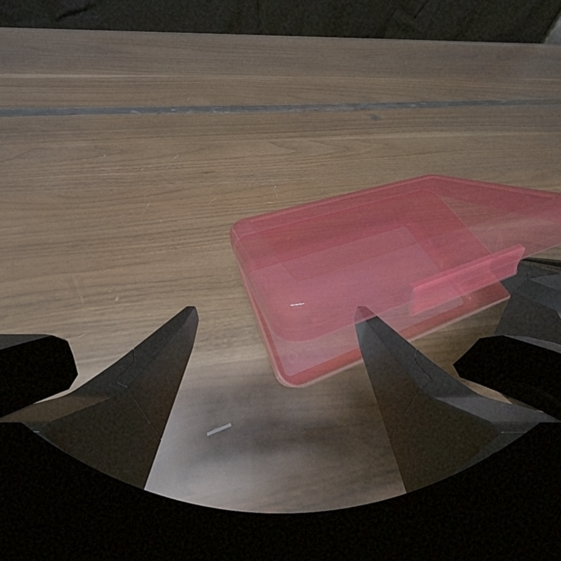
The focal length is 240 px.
which of the point at <230, 259> and the translucent pink container near <345, 275> does the camera see from farther away
[A] the point at <230, 259>
[B] the translucent pink container near <345, 275>
-> A
Out of the point at <11, 81> and the point at <43, 279>, which one is the farther away?
[A] the point at <11, 81>
[B] the point at <43, 279>
-> A
What is the distance between the camera and the point at <336, 457>?
[A] 96 millimeters
[B] 165 millimeters
-> B
